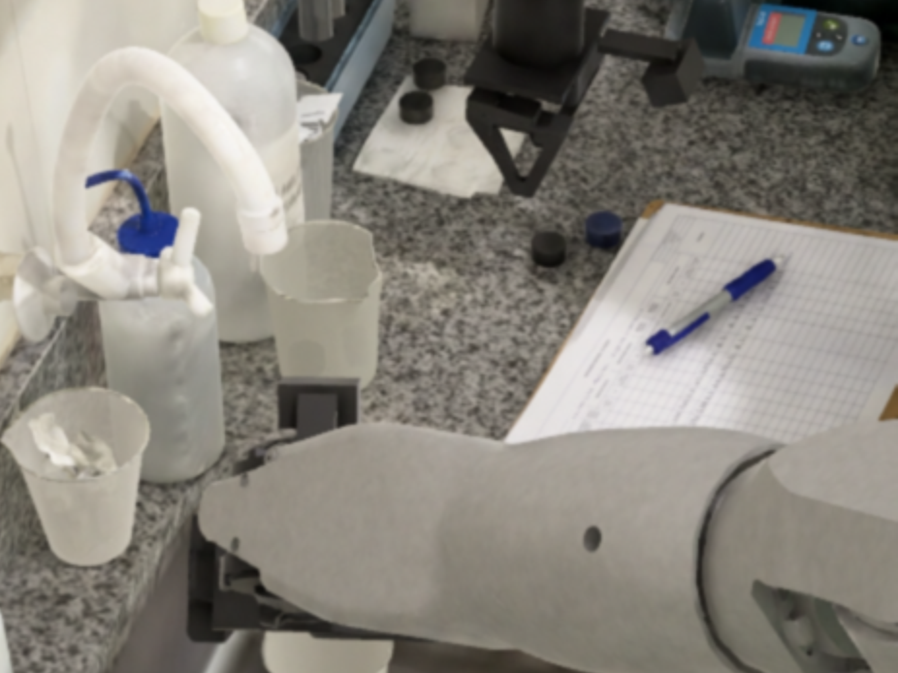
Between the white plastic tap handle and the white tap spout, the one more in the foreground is the white tap spout.
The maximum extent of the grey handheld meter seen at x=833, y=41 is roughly 0.1 metres.
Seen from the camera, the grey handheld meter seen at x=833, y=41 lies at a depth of 2.0 metres.
